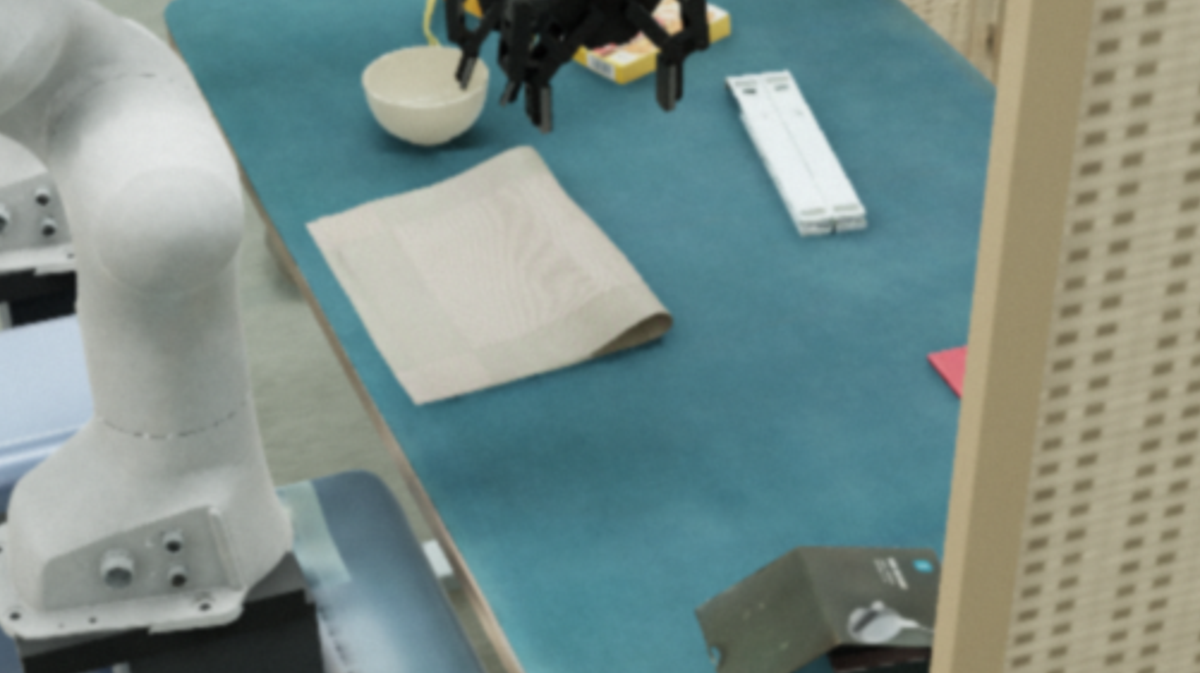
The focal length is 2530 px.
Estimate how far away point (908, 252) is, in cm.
220.9
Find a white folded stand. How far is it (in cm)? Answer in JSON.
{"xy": [803, 166], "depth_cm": 229.2}
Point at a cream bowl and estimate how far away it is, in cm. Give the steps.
Location: (434, 108)
Opposite edges: (366, 94), (485, 94)
Apparent size = 485 - 366 = 119 px
Actual size: about 10.9 cm
Depth = focal length * actual size / apparent size = 2530 * 10.9 / 119 = 231.7 cm
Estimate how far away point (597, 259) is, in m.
2.150
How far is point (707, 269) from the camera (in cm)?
219.1
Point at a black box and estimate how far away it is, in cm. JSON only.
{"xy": [829, 640], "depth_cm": 164.4}
